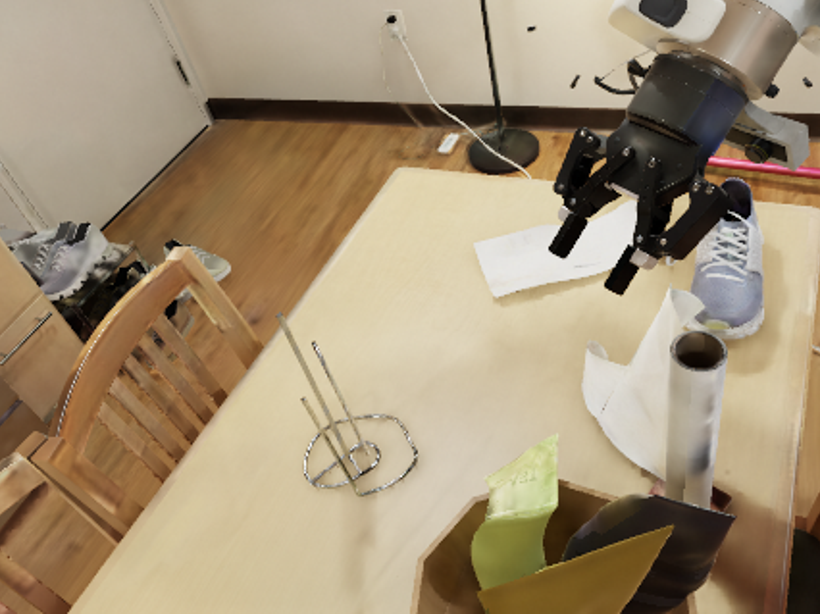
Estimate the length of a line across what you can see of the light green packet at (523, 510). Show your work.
Actual size ≈ 5.6 cm
Opposite edges: (488, 504), (550, 515)
Size in the image = √((550 - 488)² + (515 - 504)²) = 63 px
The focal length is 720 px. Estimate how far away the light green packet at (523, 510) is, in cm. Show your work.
Distance from the camera = focal length × actual size / size in the image = 720 × 5.6 / 63 = 64.0 cm
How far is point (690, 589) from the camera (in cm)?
60.8
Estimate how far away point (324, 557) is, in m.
0.84
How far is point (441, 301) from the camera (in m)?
1.12
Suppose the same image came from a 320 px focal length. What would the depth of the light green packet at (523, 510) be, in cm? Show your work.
Distance from the camera = focal length × actual size / size in the image = 320 × 5.6 / 63 = 28.4 cm
